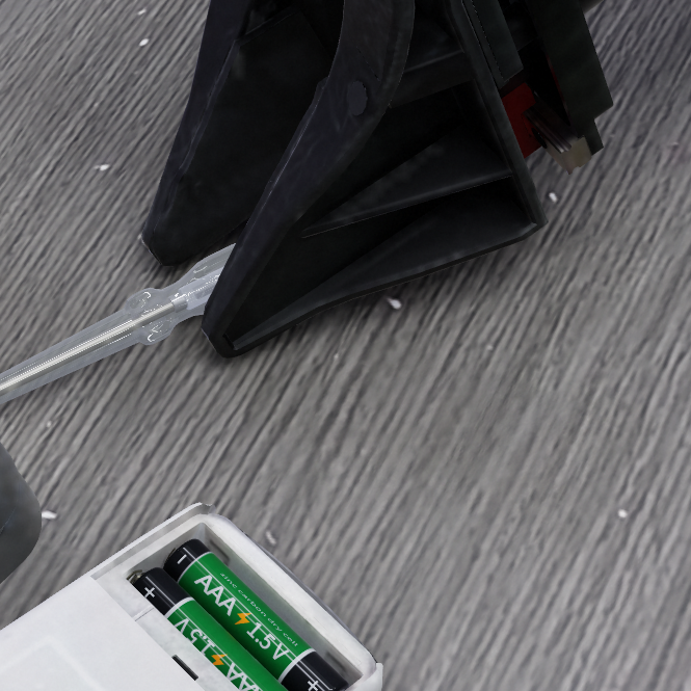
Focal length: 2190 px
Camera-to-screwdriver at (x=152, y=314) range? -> Approx. 0.498 m
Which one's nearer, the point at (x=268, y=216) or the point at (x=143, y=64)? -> The point at (x=268, y=216)
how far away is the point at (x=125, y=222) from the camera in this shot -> Approx. 0.532 m
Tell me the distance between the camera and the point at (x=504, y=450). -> Approx. 0.482 m
